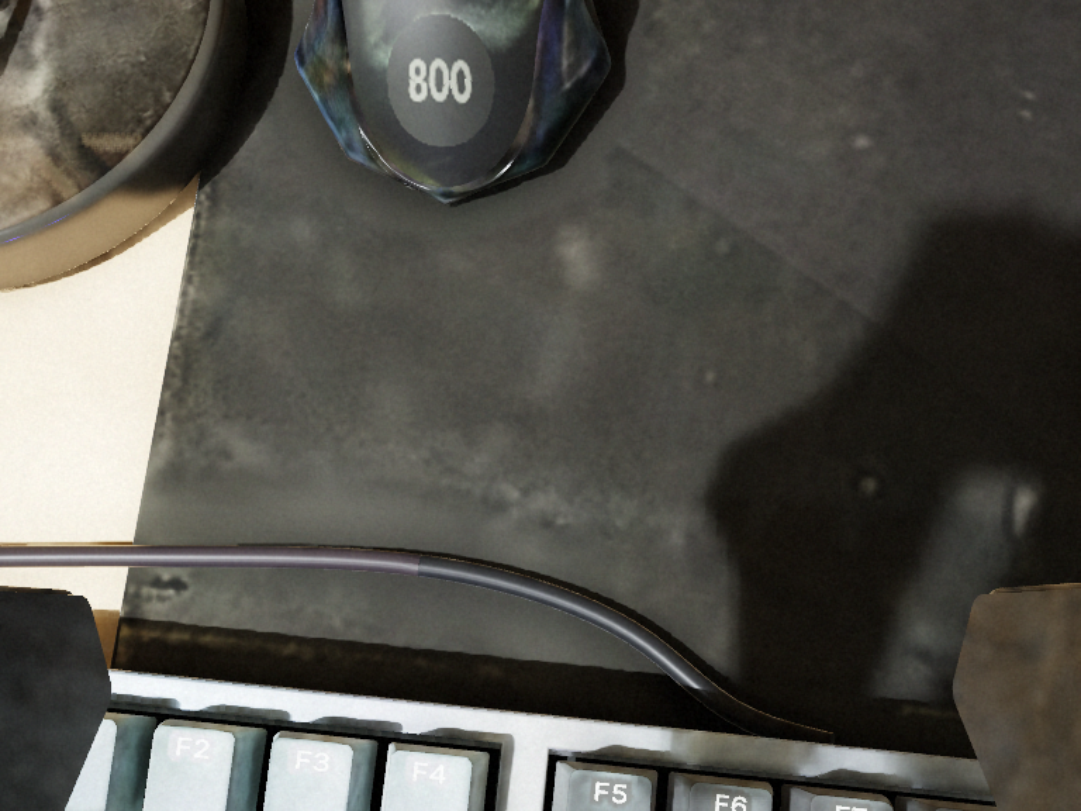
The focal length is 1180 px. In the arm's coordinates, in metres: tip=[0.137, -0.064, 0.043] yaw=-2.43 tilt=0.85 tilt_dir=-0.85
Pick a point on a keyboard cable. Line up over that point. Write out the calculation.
Keyboard cable: at (138, 555)
Where the gripper would land: (537, 709)
Offset right in the image ~ -0.079 m
Offset up in the image ~ 0.028 m
Image right, in the arm's axes = (cos(yaw), sin(yaw)) = (cos(-2.43), sin(-2.43)) = (-0.757, -0.653)
Image up, in the arm's axes = (-sin(yaw), cos(yaw)) = (0.653, -0.757)
Move = offset right * image right + offset up * image up = -0.079 * (-0.757, -0.653) + 0.028 * (0.653, -0.757) = (0.078, 0.030) m
Goal = tip + move = (0.137, -0.064) + (0.078, 0.030) = (0.215, -0.034) m
Length of the move = sqrt(0.078**2 + 0.030**2) = 0.084 m
Already lined up (within 0.02 m)? 0.084 >= 0.02, so no
